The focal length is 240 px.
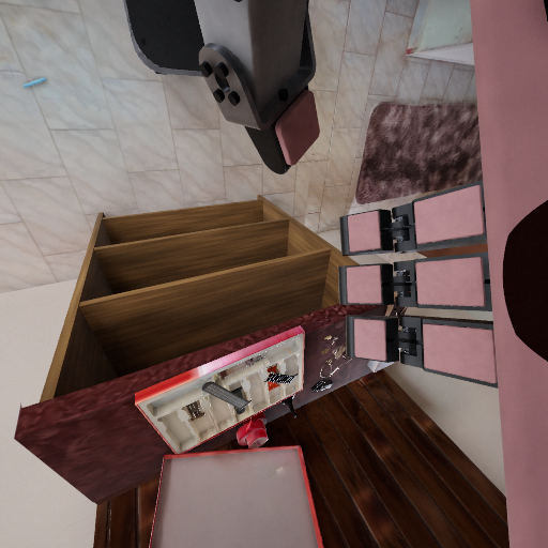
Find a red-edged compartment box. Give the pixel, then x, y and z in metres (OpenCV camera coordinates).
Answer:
(158,400), at (-0.211, 0.232, 0.448)

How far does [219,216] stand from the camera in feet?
4.39

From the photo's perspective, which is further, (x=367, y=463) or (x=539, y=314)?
(x=367, y=463)

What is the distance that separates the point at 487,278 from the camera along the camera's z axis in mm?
116

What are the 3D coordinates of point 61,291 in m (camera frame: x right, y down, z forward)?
(-1.042, 0.087, 1.201)

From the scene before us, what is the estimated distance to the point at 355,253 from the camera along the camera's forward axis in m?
0.16

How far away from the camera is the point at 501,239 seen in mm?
13

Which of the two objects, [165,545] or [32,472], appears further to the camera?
[32,472]

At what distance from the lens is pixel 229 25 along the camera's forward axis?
6.6 cm

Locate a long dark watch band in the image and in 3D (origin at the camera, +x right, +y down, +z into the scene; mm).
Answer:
[227, 396], at (-95, 251, 501)

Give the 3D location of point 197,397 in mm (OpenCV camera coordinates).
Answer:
(-145, 235, 465)

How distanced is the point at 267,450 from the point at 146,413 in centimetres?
33.7

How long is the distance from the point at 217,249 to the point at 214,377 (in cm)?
69.0

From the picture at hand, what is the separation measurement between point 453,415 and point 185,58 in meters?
1.34

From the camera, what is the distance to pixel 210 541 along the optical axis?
1.501ft

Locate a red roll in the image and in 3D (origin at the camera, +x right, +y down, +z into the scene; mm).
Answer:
(258, 437), at (-37, 386, 580)

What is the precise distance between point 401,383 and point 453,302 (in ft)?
2.87

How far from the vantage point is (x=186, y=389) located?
18.31 inches

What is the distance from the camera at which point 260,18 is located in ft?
0.21

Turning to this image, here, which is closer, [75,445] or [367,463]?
[75,445]
